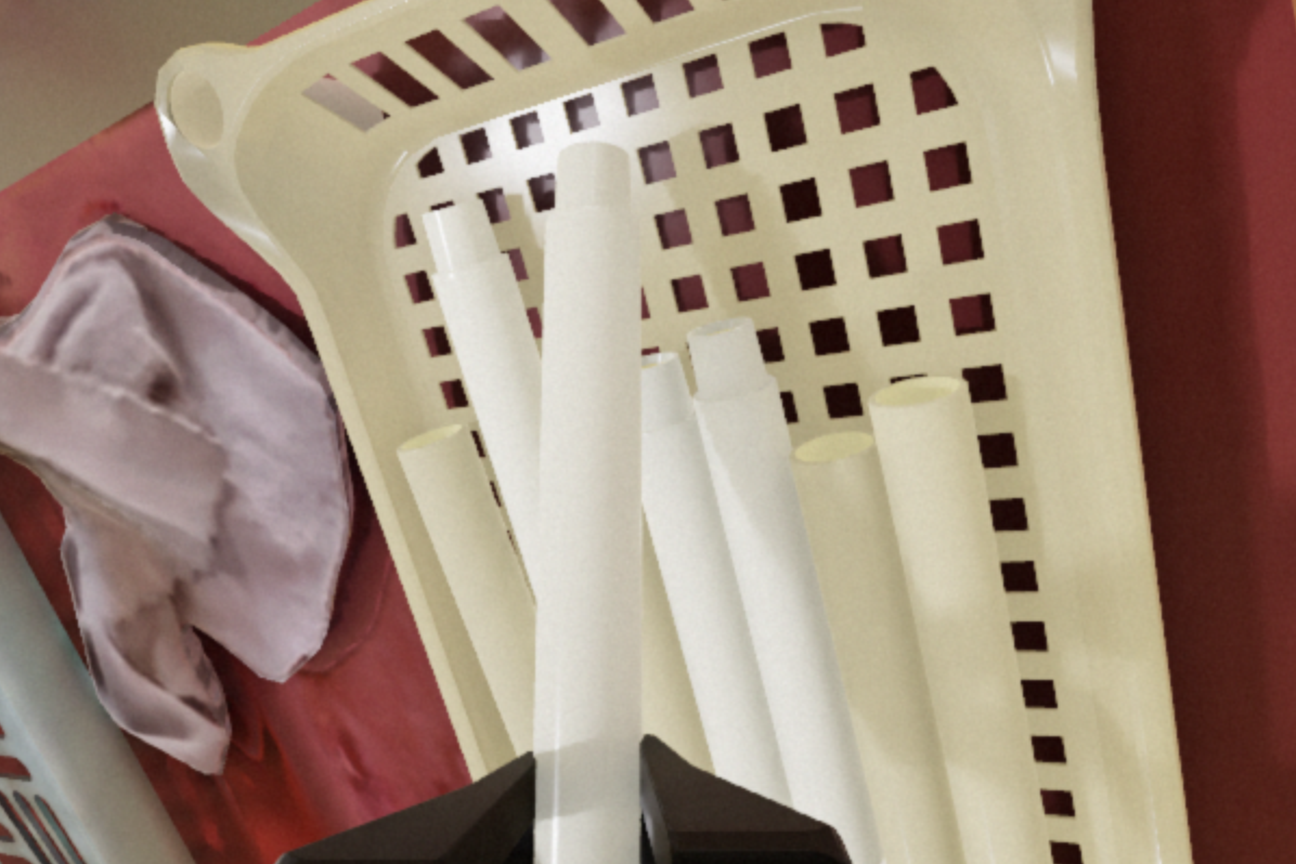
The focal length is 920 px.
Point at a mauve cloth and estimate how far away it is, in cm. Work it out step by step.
Location: (154, 369)
Edges: (64, 249), (288, 679)
Span in pixels = √((288 - 64)² + (679 - 249)²) = 485 px
True span ≈ 16.4 cm
Depth = focal length × true span / span in pixels = 920 × 16.4 / 485 = 31.1 cm
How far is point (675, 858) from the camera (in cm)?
9.8
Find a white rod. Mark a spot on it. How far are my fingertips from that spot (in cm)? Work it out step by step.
Where the fingertips would meet: at (592, 775), depth ≈ 17.5 cm
White rod: at (607, 299), depth ≈ 17.4 cm
Forward = object depth - fingertip depth = 17.4 - 17.5 = -0.1 cm
Right of the fingertips ≈ 0.3 cm
Down from the fingertips ≈ -9.0 cm
Straight-line distance = √(forward² + right² + down²) = √((-0.1)² + 0.3² + (-9.0)²) = 9.0 cm
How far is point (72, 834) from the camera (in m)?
0.368
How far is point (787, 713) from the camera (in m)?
0.219
